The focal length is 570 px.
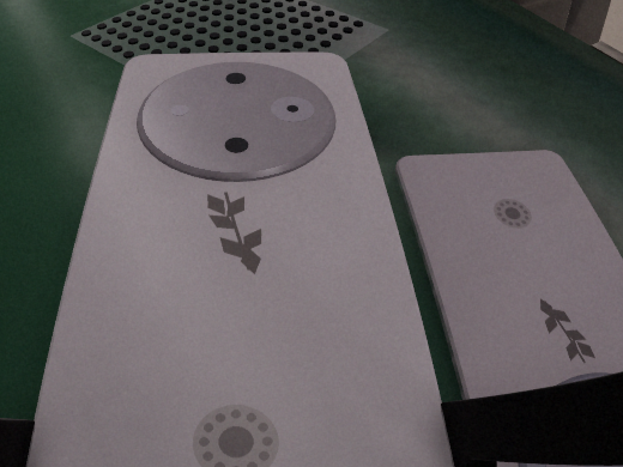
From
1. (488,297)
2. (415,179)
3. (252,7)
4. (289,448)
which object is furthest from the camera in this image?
(252,7)

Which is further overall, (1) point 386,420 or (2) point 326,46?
(2) point 326,46

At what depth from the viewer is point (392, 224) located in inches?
5.03

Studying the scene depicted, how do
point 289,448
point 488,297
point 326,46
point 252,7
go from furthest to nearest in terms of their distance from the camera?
point 252,7, point 326,46, point 488,297, point 289,448

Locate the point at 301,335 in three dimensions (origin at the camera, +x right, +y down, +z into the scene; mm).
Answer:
(-2, 19, 106)

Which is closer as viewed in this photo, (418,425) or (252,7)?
(418,425)

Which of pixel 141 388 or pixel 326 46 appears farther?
pixel 326 46

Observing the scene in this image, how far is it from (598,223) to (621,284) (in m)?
0.03

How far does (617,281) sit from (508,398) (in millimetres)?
120

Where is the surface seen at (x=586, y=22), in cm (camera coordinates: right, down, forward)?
(43.0, -29.8, 75.7)

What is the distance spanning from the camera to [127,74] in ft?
0.53

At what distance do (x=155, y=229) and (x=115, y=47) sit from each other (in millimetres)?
166

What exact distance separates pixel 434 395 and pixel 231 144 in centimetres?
7.8

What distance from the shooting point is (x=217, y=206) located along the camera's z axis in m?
0.13

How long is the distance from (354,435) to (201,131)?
0.09 meters

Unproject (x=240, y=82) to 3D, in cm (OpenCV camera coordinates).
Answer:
(-2.1, -4.4, 16.0)

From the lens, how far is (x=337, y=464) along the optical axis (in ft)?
0.29

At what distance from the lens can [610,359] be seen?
0.492 feet

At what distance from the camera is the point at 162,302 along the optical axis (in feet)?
0.35

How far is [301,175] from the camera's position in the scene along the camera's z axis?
137 millimetres

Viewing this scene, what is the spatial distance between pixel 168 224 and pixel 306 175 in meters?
0.04

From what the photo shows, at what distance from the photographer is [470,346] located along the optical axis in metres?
0.15

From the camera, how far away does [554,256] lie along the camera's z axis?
177 mm
